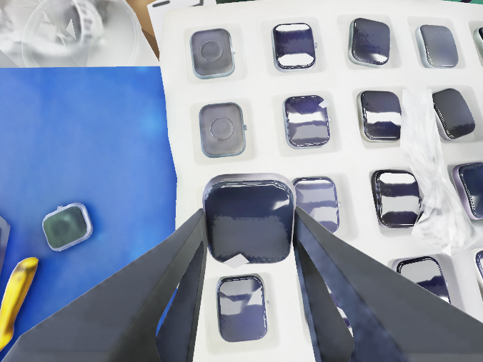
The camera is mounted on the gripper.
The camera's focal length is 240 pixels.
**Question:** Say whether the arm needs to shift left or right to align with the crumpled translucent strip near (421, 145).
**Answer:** right

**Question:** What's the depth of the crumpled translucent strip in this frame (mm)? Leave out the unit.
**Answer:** 213

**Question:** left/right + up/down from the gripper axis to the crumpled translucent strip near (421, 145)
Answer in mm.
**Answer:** right: 152, then down: 11

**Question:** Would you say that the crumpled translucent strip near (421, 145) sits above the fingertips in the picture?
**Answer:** yes

